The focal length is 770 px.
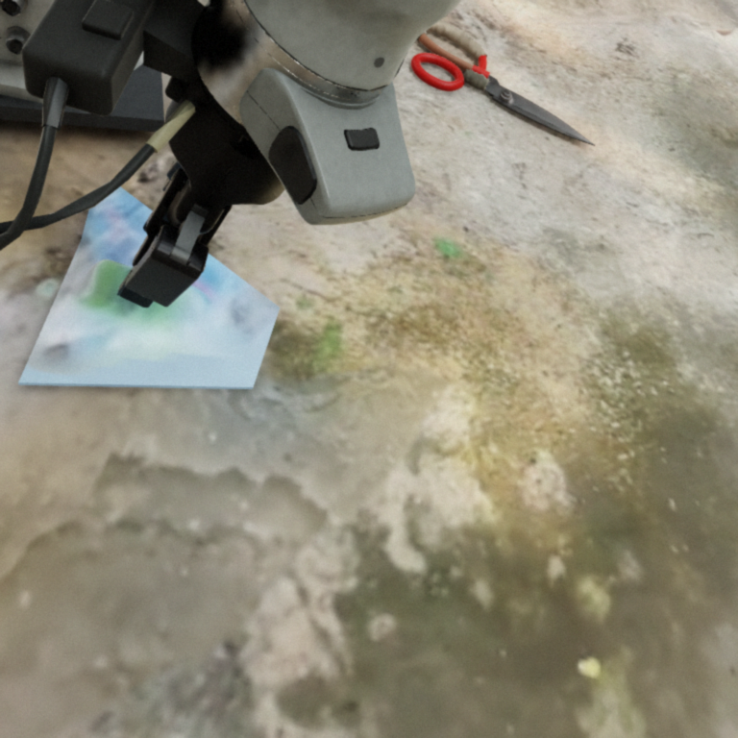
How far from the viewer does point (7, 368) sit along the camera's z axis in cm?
47.7

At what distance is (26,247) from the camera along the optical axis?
52.7 cm

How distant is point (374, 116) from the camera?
363 millimetres

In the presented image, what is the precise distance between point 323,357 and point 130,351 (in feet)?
0.428

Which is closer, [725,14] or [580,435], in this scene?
[580,435]

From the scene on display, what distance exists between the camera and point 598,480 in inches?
22.08

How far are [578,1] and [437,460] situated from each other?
662 millimetres

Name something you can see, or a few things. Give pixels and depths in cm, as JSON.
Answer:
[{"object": "scissors", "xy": [507, 100], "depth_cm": 75.7}]

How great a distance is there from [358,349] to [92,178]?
23.7 centimetres

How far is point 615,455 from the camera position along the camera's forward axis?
1.899 ft

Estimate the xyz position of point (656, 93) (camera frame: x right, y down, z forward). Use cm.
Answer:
(31.9, -30.5, 85.3)

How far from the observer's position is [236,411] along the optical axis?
50.5 centimetres

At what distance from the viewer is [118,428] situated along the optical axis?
1.564ft

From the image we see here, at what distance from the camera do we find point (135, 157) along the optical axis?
0.354 meters

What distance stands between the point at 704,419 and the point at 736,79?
20.17 inches

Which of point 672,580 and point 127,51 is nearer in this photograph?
point 127,51

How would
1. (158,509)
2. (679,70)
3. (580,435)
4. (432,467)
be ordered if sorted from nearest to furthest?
1. (158,509)
2. (432,467)
3. (580,435)
4. (679,70)

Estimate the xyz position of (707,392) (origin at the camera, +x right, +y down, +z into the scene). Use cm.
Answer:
(28.1, 2.0, 64.0)
